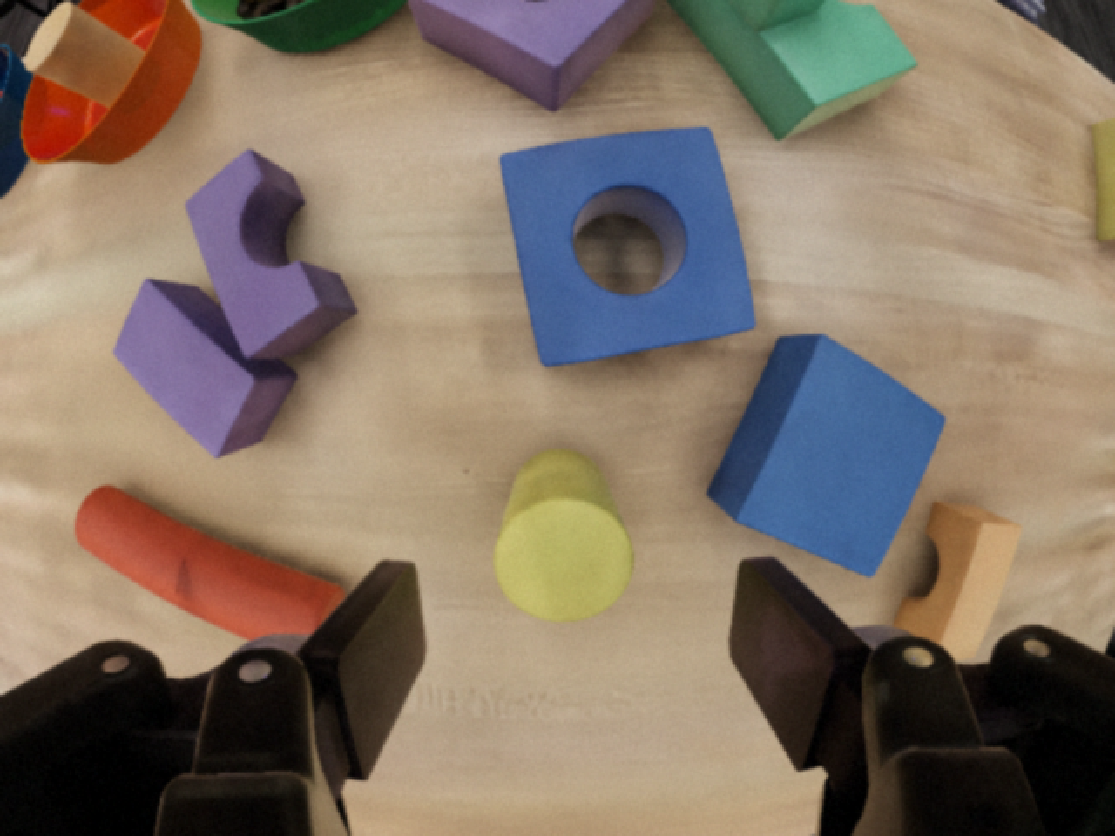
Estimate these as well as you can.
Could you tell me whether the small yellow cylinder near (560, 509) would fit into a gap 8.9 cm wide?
Yep.

